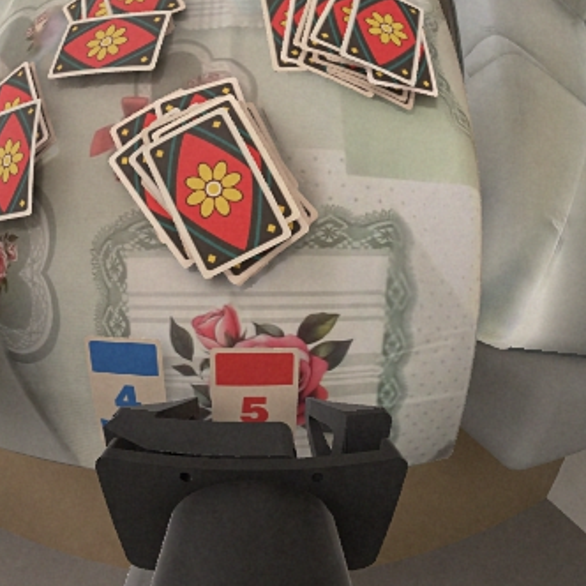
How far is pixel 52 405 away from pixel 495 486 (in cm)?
203.0

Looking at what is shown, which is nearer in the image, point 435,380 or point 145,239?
point 145,239

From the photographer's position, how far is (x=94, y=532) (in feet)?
3.44

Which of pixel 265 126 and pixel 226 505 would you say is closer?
pixel 226 505

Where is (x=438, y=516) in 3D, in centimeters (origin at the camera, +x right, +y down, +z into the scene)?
(80.8, 117.5, 128.0)

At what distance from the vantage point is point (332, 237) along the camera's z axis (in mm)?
185

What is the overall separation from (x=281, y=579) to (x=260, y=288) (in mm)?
150

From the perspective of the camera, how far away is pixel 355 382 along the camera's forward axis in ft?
0.65

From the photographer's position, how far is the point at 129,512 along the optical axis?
0.08 m

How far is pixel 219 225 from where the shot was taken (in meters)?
0.17

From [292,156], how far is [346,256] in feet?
0.22

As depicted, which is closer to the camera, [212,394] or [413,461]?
[212,394]

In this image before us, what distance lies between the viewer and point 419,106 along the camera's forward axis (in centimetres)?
18.2

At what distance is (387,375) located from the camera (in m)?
0.20

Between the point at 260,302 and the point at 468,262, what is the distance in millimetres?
147

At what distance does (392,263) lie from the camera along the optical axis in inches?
7.57

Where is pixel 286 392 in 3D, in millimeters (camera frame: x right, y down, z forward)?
(-3, 62, 192)

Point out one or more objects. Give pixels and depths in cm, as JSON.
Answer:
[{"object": "cards", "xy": [173, 120], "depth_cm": 15.5}]
